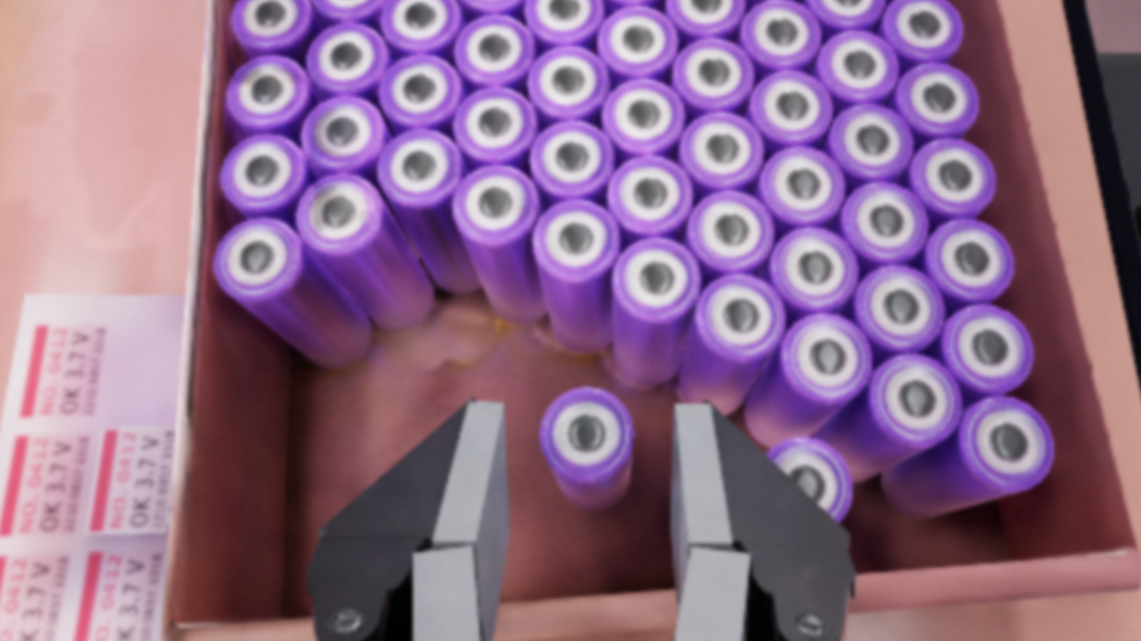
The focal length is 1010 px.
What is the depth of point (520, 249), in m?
0.21
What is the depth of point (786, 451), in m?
0.19
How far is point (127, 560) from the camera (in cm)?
24.7
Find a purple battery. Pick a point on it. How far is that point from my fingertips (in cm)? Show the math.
Where the fingertips would meet: at (590, 471), depth ~ 17.7 cm
Purple battery: at (596, 453), depth ~ 19.2 cm
Forward = object depth - fingertip depth = 19.2 - 17.7 = 1.5 cm
Right of the fingertips ~ 0.1 cm
Down from the fingertips ~ 0.1 cm
Straight-line distance = sqrt(forward**2 + right**2 + down**2) = sqrt(1.5**2 + 0.1**2 + 0.1**2) = 1.5 cm
